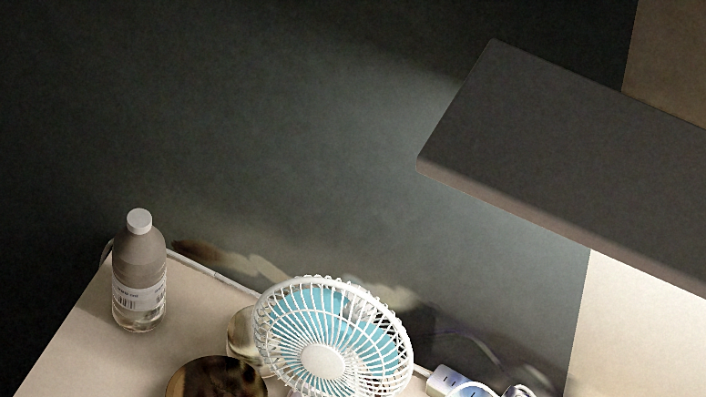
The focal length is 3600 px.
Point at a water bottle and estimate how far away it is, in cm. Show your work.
Location: (147, 262)
Edges: (112, 278), (165, 278)
Span in pixels = 165 - 112 = 53 px
Real span ≈ 6.4 cm
Depth = focal length * real span / span in pixels = 3600 * 6.4 / 53 = 434.7 cm
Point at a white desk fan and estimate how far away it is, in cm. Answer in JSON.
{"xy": [336, 315], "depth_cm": 416.2}
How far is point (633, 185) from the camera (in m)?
3.776
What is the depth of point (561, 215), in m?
3.748
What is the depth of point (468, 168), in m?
3.771
